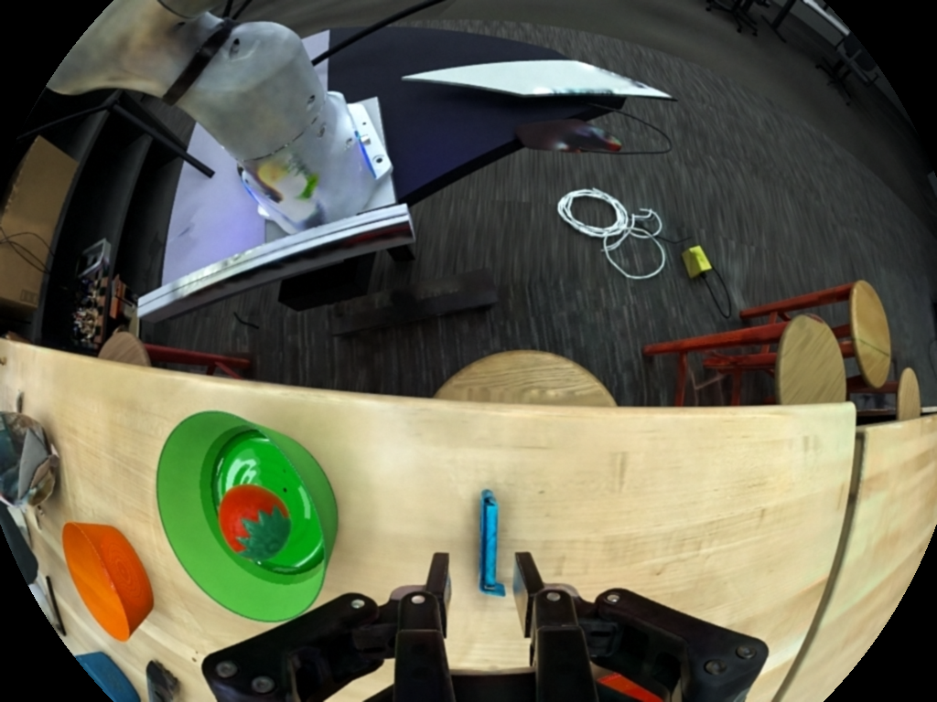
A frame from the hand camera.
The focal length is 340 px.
Compute the left/right, up/down and forward/back components of the move to the red toy, in the hand frame.
11 cm left / 2 cm up / 1 cm forward

How far does the spot at (756,513) sit to either side of the jaws?
21 cm right

Please give the horizontal and the vertical move that line up the jaws with the spot at (539,506).
3 cm right / 1 cm up

